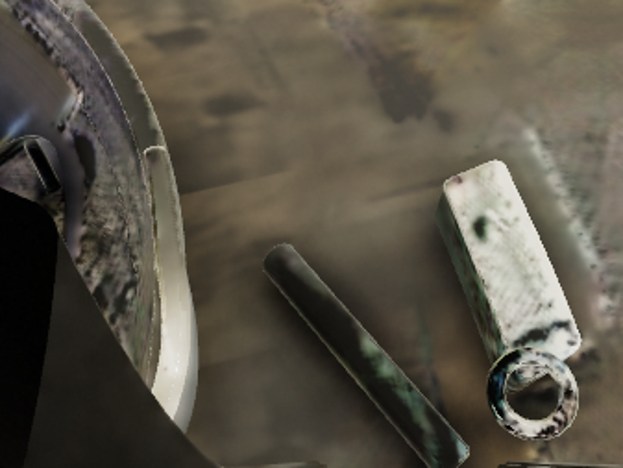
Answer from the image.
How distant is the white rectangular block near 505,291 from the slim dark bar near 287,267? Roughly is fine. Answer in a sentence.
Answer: The estimated distance from the white rectangular block near 505,291 to the slim dark bar near 287,267 is 0.06 m.
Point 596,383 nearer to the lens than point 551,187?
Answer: Yes.
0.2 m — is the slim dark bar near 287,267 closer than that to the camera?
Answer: Yes.
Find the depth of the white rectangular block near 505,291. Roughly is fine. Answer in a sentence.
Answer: The camera sees the white rectangular block near 505,291 at a depth of 0.16 m.
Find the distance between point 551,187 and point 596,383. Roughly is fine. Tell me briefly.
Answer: Straight-line distance, point 551,187 to point 596,383: 0.06 m.
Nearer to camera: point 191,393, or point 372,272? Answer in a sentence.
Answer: For point 191,393 versus point 372,272, closer to the camera is point 191,393.
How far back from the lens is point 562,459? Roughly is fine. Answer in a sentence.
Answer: In this image, the depth of point 562,459 is roughly 0.16 m.
